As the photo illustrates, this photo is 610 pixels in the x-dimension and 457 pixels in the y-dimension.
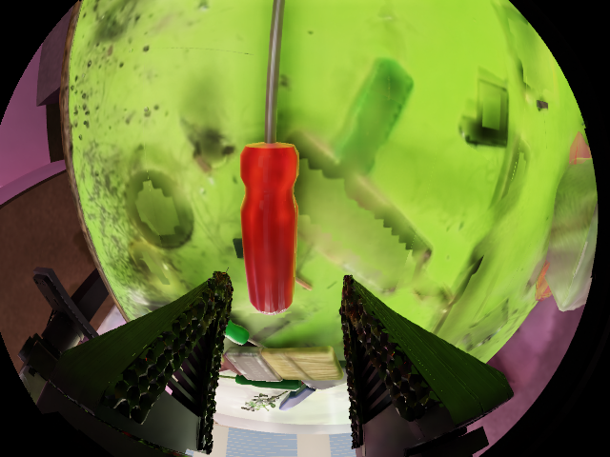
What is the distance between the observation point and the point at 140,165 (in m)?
0.116

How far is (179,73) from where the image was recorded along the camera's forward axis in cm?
9.2

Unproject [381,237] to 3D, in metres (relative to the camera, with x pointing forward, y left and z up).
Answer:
(0.149, -0.054, -0.006)

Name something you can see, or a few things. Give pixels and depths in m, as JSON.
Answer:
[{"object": "red handled screwdriver", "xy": [277, 260], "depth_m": 0.118}, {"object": "paint brush", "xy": [288, 358], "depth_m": 0.179}, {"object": "green handled screwdriver", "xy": [266, 384], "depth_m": 0.202}]

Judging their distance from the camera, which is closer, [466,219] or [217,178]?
[217,178]

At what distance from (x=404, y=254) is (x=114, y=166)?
227 mm

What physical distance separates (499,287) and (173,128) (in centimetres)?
35.8

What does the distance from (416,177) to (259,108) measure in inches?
4.10

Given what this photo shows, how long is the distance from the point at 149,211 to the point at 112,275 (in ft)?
0.343

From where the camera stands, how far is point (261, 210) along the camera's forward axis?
0.104 m

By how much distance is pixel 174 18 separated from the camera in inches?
2.85

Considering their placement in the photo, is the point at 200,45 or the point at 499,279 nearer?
the point at 200,45

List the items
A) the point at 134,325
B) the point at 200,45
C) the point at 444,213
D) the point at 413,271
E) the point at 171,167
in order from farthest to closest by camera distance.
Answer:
1. the point at 413,271
2. the point at 444,213
3. the point at 171,167
4. the point at 200,45
5. the point at 134,325

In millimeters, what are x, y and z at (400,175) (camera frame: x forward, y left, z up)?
(128, -60, 33)

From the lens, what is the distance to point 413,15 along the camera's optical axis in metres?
0.077

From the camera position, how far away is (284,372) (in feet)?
0.629

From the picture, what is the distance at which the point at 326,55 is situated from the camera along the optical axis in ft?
0.307

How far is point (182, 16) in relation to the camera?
0.239 feet
